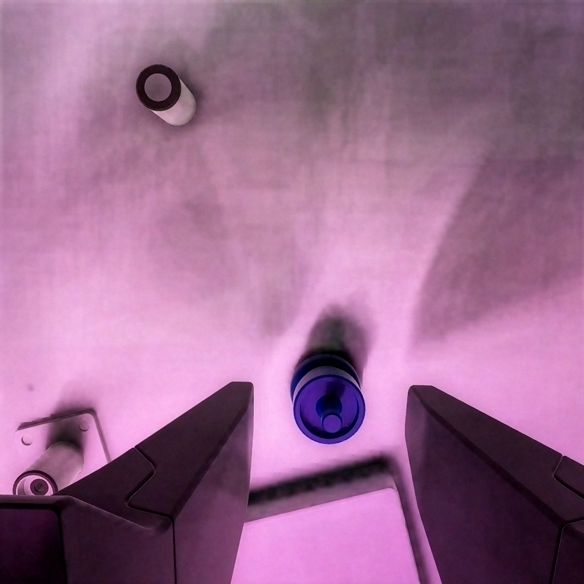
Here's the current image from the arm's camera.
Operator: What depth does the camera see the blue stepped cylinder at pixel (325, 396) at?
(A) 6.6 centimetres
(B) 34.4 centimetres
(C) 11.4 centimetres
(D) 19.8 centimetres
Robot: (C) 11.4 centimetres
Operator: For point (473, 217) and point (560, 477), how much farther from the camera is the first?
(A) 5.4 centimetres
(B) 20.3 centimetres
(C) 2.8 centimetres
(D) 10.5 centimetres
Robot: (A) 5.4 centimetres
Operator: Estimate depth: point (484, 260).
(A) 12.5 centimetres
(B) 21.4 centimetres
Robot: (A) 12.5 centimetres
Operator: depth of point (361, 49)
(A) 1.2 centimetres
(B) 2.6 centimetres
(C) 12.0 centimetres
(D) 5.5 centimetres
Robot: (C) 12.0 centimetres
